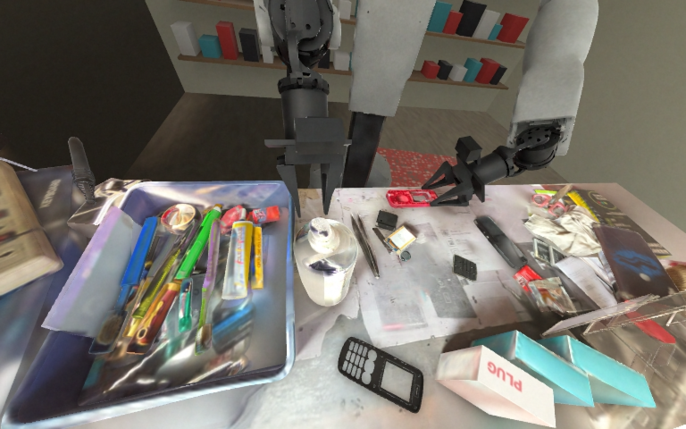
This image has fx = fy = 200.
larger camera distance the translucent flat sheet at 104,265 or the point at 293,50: The translucent flat sheet at 104,265.
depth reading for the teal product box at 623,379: 22.1 centimetres.
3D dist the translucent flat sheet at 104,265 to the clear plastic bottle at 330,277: 29.3 centimetres.
